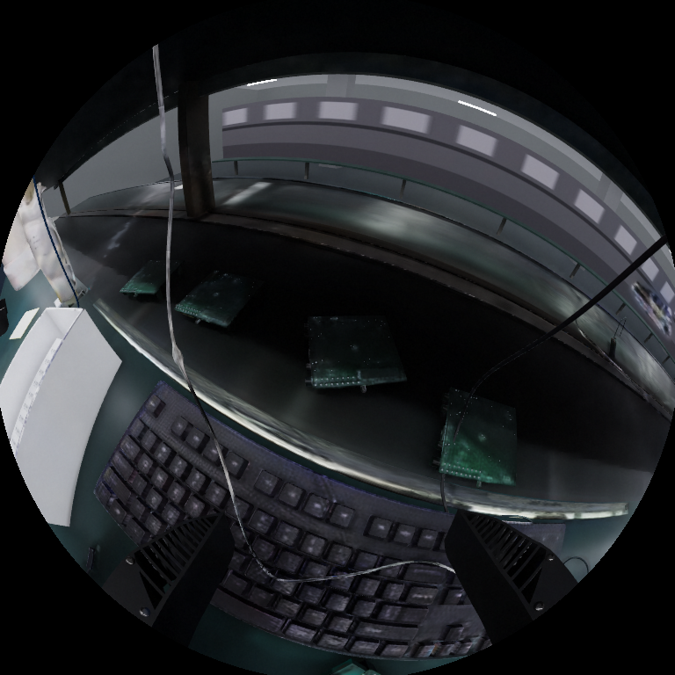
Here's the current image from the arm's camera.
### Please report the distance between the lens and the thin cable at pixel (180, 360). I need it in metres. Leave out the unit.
0.102

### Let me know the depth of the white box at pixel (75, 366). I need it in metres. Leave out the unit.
0.130

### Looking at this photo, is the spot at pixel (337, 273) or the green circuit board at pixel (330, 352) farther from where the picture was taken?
spot at pixel (337, 273)

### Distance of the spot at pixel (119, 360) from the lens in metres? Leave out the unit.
0.203

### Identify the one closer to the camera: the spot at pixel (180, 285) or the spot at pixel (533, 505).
spot at pixel (533, 505)

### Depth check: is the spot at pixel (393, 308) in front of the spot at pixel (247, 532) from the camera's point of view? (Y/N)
N

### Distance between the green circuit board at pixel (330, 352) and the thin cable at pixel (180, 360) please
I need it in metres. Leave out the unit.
0.152

